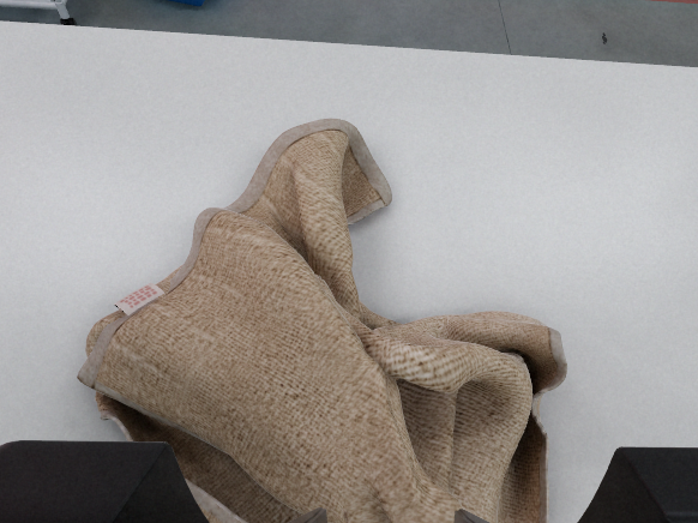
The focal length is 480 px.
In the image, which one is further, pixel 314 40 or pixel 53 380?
pixel 314 40

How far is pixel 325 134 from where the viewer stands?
33.4 cm

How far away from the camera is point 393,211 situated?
0.374 meters

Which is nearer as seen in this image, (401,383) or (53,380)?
(401,383)

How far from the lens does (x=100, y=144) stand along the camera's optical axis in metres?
0.399

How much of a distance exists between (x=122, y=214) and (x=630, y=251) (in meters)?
0.381

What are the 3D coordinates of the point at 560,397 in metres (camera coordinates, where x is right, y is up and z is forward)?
(0.138, -0.089, 0.300)

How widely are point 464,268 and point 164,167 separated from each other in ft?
0.788

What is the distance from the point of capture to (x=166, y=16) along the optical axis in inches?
70.35

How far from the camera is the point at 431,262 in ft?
1.153

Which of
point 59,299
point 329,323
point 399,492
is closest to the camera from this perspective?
point 399,492

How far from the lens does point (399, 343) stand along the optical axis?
0.233 m

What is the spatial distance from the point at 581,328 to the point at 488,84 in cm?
24.9

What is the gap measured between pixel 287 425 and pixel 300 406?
1.1 cm

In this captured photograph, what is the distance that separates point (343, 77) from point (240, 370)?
0.306 m

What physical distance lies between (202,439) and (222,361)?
0.166 feet

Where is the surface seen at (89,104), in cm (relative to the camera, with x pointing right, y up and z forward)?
(-20.8, 12.5, 42.1)

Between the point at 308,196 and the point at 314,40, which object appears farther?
the point at 314,40

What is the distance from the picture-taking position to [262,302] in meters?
0.253

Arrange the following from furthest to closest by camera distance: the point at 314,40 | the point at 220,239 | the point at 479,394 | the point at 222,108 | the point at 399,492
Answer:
1. the point at 314,40
2. the point at 222,108
3. the point at 220,239
4. the point at 479,394
5. the point at 399,492

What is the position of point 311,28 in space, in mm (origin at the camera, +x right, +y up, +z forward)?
(-127, 820, 1791)

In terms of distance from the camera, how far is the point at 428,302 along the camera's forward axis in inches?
13.15

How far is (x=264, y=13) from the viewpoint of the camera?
1821mm
